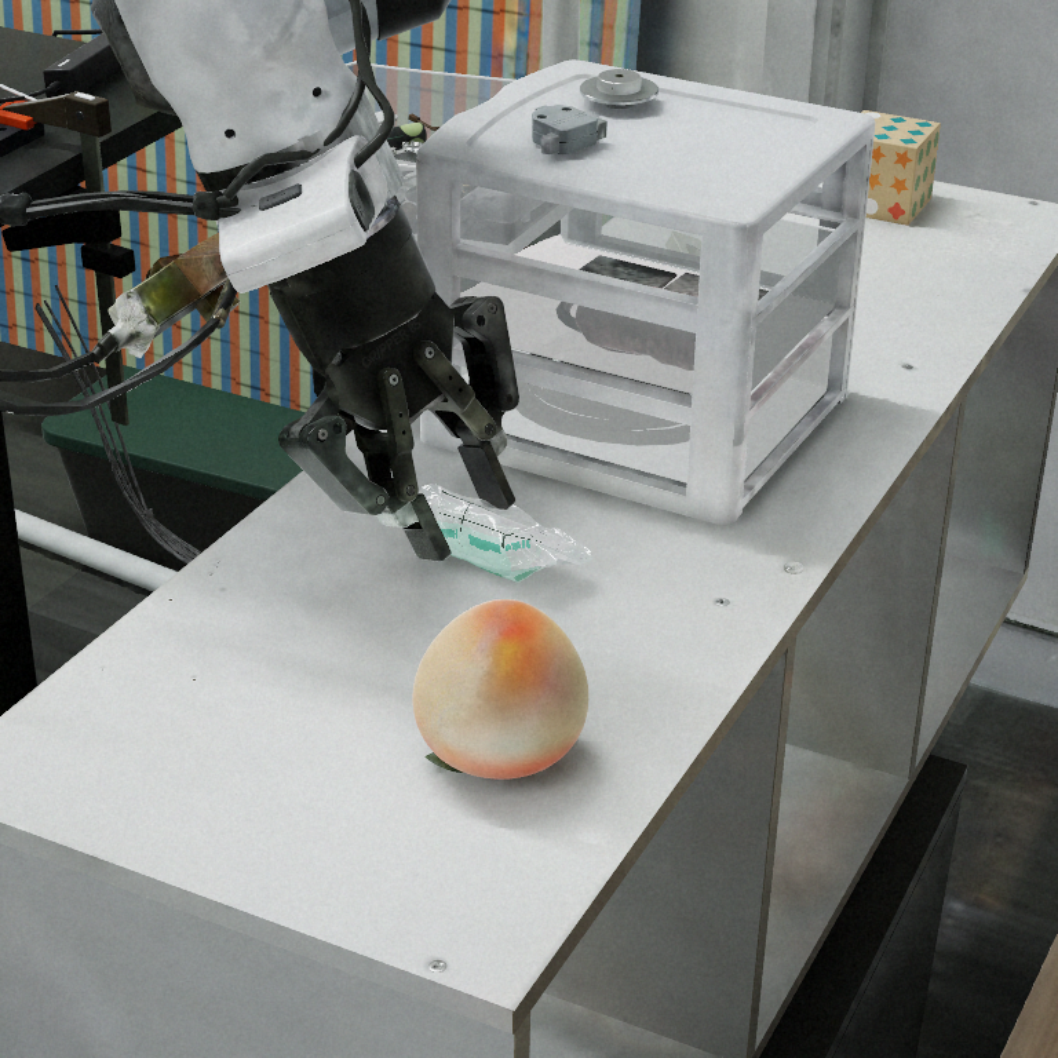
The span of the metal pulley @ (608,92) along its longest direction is 4.3 centimetres.
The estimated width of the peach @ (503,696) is 7.6 centimetres.
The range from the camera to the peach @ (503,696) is 88.1 centimetres.
